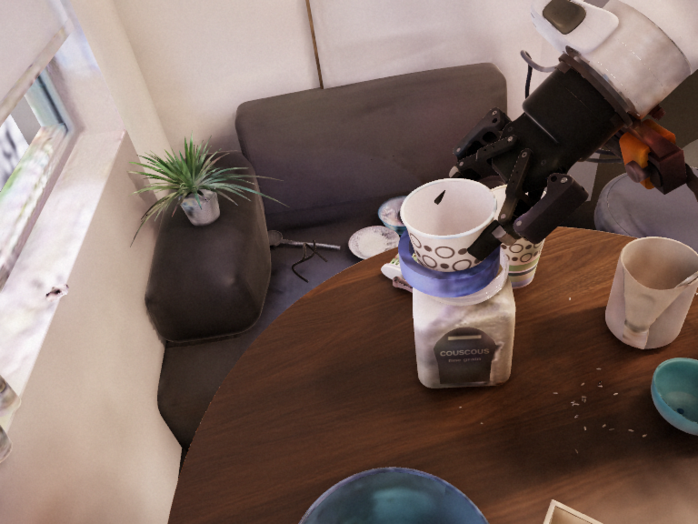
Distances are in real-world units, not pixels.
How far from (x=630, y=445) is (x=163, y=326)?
1339 mm

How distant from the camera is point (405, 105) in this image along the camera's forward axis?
75.77 inches

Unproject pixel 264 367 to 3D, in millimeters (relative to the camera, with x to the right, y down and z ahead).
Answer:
(-103, 130, 681)

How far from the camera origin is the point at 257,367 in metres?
0.683

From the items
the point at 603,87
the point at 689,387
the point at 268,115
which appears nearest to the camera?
the point at 603,87

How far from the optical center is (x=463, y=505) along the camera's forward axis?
18.50 inches

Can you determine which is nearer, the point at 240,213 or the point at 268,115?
the point at 240,213

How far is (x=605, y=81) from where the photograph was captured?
0.436 m

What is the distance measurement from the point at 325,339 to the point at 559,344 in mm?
279

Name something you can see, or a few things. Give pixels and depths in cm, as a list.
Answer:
- white jug (649, 297): 56.4 cm
- patterned cup (433, 249): 49.7 cm
- blue ring (472, 281): 50.9 cm

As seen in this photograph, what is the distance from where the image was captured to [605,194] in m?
1.811

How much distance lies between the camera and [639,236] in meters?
1.645

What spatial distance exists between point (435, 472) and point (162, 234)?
54.92 inches

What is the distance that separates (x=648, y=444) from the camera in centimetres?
54.6

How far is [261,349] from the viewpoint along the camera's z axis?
0.703m

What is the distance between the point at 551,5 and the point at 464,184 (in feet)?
0.543

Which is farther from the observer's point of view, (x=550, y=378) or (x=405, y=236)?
(x=550, y=378)

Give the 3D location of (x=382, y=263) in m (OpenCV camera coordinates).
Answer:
(0.047, 0.002, 0.791)
